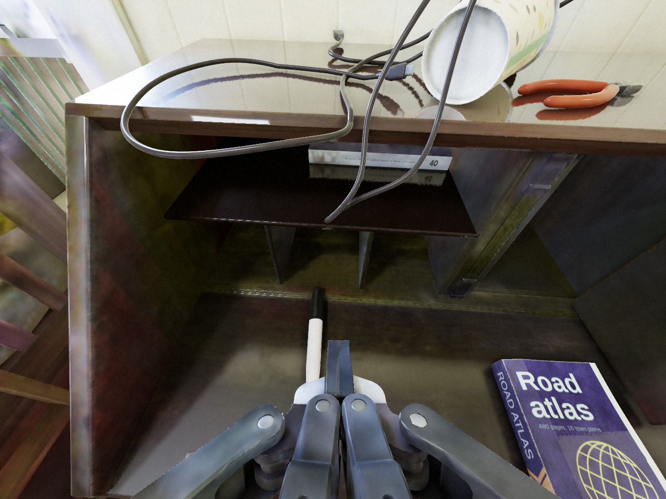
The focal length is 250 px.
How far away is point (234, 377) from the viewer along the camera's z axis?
30.2 cm

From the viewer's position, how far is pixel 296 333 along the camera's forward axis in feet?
1.112

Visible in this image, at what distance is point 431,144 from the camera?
0.189 metres

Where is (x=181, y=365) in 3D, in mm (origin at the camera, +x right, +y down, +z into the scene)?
(-188, 143, 310)

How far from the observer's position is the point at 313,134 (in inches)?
7.91

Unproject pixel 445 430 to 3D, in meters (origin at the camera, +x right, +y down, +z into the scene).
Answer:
(0.035, 0.056, 0.077)

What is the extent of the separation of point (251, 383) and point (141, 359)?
0.393ft

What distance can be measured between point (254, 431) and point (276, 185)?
0.964ft

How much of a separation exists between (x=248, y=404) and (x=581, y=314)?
0.457 m

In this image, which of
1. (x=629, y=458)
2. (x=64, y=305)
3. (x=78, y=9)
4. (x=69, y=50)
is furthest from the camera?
(x=64, y=305)

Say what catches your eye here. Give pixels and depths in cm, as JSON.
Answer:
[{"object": "white marker", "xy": [314, 351], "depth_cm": 30.6}, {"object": "cable", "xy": [398, 73], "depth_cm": 21.6}]

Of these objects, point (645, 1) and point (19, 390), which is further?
point (19, 390)

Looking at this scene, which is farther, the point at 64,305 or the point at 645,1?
the point at 64,305

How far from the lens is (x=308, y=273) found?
0.399 metres

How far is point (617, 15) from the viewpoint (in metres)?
0.345

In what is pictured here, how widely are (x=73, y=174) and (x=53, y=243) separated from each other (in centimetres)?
62.7

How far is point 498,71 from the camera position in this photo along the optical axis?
0.597 feet

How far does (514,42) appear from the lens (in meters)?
0.167
